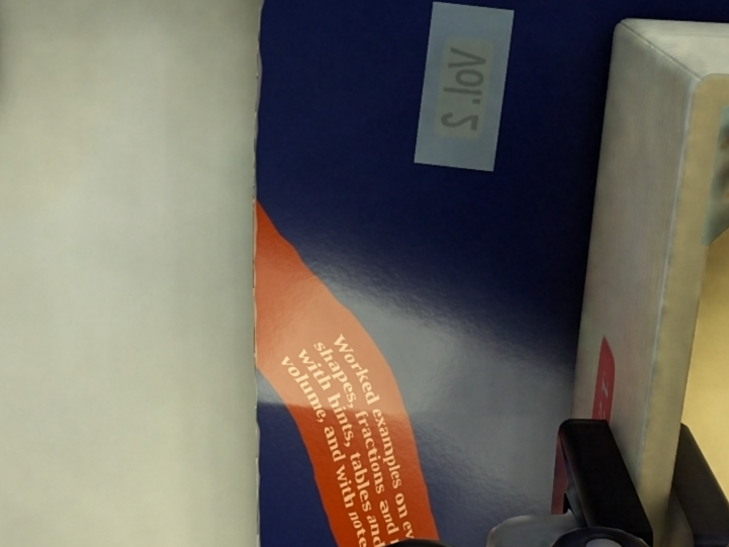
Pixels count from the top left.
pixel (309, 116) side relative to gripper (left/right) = left
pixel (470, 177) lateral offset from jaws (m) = 0.020 left
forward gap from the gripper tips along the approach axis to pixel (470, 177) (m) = 0.039
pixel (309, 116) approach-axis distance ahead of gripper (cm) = 4.0
